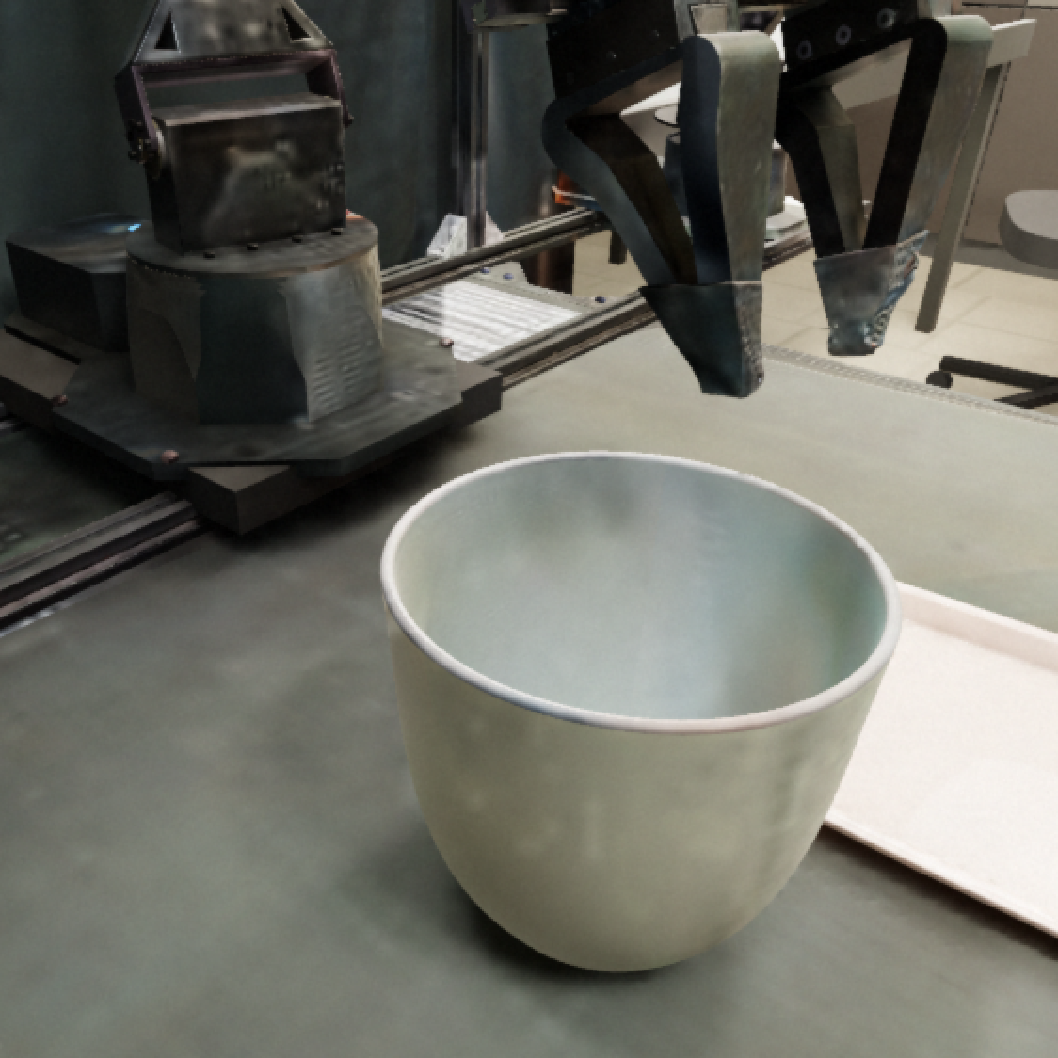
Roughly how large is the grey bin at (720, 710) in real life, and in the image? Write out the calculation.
True size ≈ 14.2 cm
Edge pixels: (505, 929), (695, 461)
Apparent size = √((695 − 505)² + (929 − 461)²) = 505 px
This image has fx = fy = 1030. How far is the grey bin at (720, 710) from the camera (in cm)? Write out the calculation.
Depth = focal length × true size / apparent size = 1030 × 14.2 / 505 = 29.0 cm
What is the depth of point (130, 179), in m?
0.673
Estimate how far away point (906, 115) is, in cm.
25.4
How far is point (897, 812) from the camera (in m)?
0.330
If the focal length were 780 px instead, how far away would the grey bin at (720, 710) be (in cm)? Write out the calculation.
Depth = focal length × true size / apparent size = 780 × 14.2 / 505 = 21.9 cm
